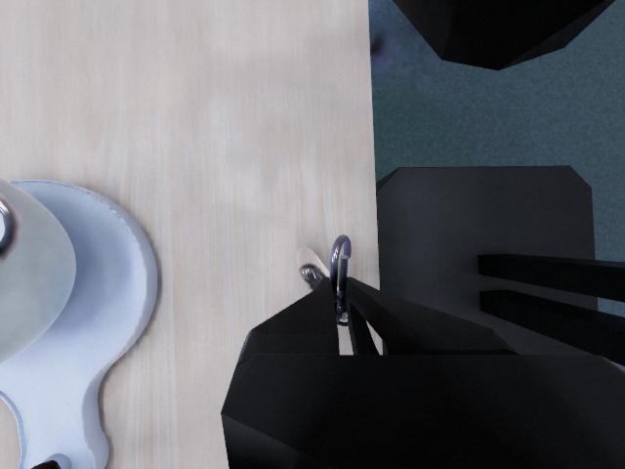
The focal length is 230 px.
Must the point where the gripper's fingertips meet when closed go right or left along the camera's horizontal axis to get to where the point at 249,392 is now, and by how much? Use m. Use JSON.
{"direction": "left", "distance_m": 0.023}

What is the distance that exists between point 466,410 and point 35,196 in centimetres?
29.2

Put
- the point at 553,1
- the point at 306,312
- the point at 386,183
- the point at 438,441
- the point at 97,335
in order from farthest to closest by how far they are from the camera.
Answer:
the point at 386,183 > the point at 97,335 > the point at 306,312 > the point at 438,441 > the point at 553,1

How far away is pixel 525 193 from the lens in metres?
0.61

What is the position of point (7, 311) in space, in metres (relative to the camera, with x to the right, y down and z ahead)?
(-0.160, 0.040, 0.120)

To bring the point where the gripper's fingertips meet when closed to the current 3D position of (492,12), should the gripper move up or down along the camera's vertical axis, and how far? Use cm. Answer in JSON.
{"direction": "up", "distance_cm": 4.2}

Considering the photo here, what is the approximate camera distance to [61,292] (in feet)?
0.48

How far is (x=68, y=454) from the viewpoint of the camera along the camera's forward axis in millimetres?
182

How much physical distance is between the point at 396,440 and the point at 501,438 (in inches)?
0.57

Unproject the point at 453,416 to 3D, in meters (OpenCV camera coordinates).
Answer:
(0.021, 0.028, 0.035)

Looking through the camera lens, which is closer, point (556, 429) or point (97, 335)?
point (556, 429)

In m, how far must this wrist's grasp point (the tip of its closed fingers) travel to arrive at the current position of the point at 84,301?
0.21

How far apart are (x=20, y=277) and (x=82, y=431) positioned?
14.8 centimetres

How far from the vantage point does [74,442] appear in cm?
18.2

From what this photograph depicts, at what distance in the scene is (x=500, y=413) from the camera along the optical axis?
3.5cm

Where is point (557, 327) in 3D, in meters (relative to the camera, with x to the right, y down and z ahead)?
(0.447, 0.171, 0.418)

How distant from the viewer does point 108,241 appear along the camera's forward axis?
0.19 meters

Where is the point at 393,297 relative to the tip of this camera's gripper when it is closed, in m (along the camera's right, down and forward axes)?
(0.014, -0.008, -0.047)

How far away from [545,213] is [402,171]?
1.338 feet

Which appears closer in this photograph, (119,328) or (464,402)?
(464,402)

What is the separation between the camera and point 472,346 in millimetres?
44

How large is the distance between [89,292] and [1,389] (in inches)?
3.81

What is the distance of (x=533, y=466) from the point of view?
0.03 metres

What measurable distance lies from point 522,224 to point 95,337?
0.85 metres

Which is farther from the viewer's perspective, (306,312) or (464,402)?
(306,312)

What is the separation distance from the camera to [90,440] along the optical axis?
0.18m

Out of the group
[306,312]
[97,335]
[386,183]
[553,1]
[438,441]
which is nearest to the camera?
[553,1]
